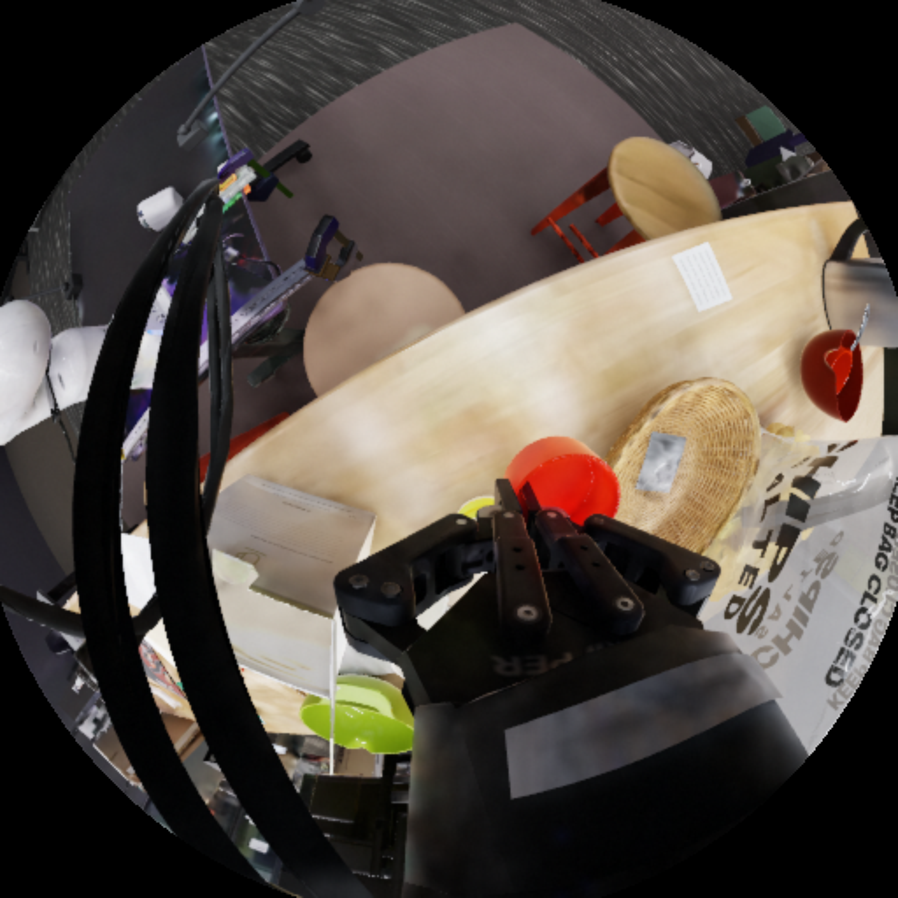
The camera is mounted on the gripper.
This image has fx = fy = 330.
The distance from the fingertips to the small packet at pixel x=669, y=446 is 0.205 m.
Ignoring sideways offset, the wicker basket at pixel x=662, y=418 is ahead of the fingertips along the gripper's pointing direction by 0.101 m.
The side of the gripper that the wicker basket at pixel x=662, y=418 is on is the right.
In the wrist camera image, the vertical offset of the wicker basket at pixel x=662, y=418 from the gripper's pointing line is 0.026 m up.
